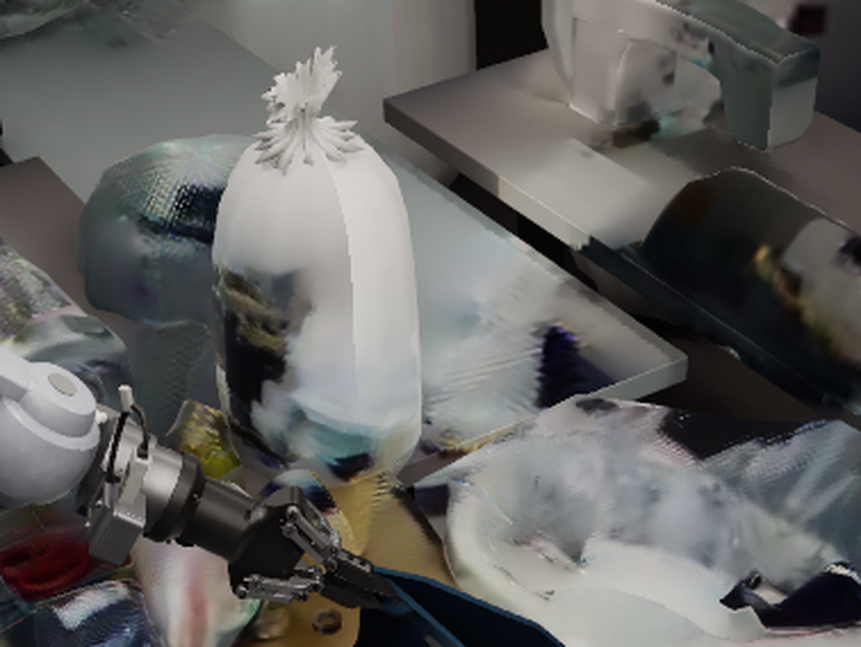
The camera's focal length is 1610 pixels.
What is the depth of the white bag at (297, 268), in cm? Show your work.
Actual size ~ 23.4 cm
Opposite edges: (212, 274), (414, 261)
Apparent size = sqrt((414 - 212)**2 + (274 - 261)**2) = 202 px
Depth = focal length * actual size / apparent size = 1610 * 23.4 / 202 = 186.5 cm
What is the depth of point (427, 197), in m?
2.53
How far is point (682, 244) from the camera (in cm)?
208.1
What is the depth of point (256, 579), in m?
1.18
